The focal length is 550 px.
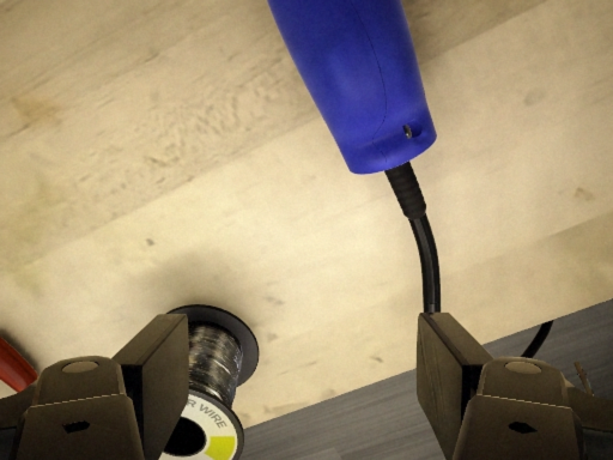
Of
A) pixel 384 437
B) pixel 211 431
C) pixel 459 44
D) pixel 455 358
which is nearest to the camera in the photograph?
pixel 455 358

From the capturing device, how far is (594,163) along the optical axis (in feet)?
0.727

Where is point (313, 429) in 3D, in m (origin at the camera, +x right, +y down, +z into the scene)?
(0.019, 0.577, 1.593)

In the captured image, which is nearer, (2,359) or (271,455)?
(2,359)

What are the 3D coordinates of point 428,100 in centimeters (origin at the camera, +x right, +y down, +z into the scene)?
(4.7, -5.0, 21.4)

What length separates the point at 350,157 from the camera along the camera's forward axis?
0.183 metres

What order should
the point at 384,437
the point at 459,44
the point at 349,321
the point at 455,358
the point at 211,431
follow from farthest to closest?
the point at 384,437, the point at 349,321, the point at 211,431, the point at 459,44, the point at 455,358

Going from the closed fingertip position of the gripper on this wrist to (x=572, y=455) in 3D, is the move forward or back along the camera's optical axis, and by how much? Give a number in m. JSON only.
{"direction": "back", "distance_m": 0.083}

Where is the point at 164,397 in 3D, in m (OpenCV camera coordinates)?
(-0.028, 0.033, 0.107)

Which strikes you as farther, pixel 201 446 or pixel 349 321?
pixel 349 321

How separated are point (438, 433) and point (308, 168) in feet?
0.455

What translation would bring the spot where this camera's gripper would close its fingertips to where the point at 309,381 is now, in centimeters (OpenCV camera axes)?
(0.2, 4.8, 14.9)

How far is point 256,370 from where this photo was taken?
0.924 feet

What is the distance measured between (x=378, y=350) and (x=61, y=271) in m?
0.157

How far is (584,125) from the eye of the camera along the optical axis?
21.5 centimetres

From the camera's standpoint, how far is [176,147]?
0.228 metres

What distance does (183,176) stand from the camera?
234 millimetres

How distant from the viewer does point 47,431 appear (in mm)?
55

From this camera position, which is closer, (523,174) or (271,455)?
(523,174)

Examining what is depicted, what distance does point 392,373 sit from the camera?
0.910ft

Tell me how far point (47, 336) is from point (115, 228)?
7.7 cm

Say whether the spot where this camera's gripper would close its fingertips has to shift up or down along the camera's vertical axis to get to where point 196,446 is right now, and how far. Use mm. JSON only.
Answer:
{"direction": "down", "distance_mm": 63}

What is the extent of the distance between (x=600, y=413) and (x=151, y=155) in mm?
193

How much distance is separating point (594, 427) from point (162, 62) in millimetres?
190

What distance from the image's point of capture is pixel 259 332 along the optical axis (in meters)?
0.270

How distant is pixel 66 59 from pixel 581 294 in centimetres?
24.1

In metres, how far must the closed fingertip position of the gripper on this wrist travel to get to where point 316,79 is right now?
0.078
